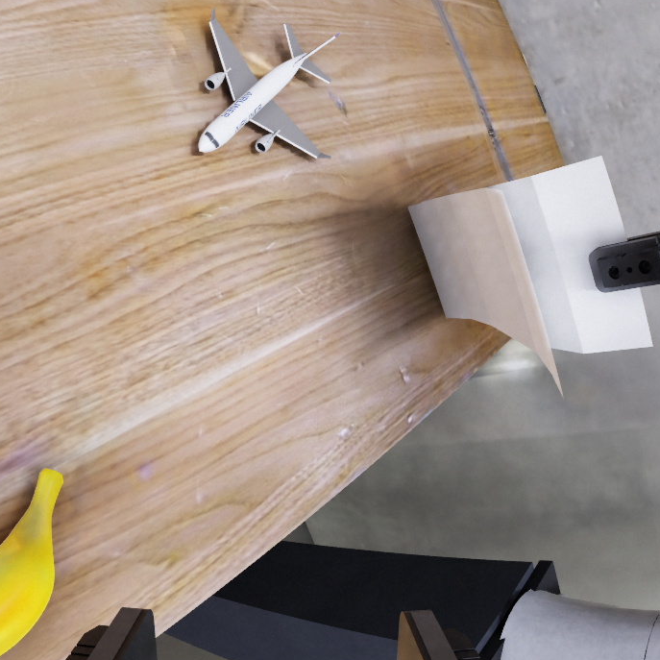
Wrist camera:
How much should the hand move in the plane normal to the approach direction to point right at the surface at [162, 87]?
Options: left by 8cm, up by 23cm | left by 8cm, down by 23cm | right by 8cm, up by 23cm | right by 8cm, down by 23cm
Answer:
left by 8cm, up by 23cm
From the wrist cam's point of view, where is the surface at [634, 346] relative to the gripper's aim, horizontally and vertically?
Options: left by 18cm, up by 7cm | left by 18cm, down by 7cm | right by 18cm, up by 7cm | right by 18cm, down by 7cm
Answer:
right by 18cm, up by 7cm
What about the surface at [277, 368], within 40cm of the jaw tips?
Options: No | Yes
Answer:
Yes
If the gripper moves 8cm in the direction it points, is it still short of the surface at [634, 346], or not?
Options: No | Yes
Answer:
Yes
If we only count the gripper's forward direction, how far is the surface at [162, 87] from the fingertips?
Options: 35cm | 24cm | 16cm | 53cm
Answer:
24cm
